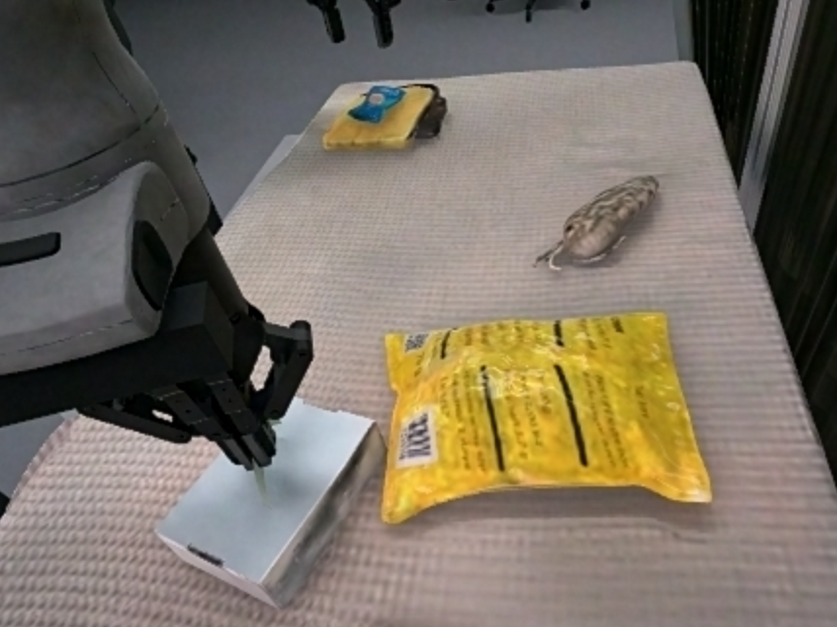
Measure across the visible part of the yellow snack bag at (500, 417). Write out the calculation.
Real size ≈ 21.5 cm
Endpoints: (391, 425), (686, 405)
Size in pixels = sqrt((686 - 391)^2 + (425 - 405)^2) = 296 px
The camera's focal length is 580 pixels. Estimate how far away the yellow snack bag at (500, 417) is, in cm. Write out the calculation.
Depth = focal length * real size / size in pixels = 580 * 21.5 / 296 = 42.1 cm
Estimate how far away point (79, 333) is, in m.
0.183
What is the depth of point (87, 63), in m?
0.189
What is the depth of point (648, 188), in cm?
60.9
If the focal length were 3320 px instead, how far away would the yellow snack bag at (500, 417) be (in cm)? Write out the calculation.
Depth = focal length * real size / size in pixels = 3320 * 21.5 / 296 = 241.1 cm
